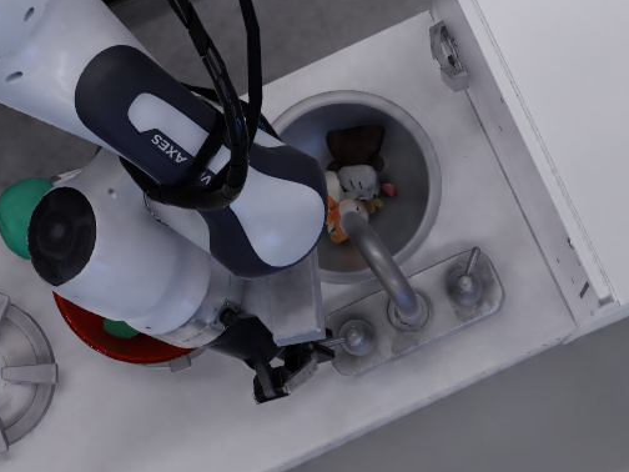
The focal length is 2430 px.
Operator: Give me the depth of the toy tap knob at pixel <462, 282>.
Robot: 199 cm
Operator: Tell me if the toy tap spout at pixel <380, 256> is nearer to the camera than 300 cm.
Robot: Yes
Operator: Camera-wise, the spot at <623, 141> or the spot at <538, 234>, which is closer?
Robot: The spot at <623, 141>
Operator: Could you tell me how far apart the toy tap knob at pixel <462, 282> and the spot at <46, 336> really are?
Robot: 36 cm
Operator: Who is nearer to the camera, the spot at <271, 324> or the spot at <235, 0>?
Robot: The spot at <271, 324>
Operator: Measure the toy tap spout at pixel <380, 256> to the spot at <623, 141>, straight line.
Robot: 28 cm
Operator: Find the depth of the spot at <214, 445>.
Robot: 206 cm
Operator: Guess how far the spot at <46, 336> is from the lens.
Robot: 207 cm
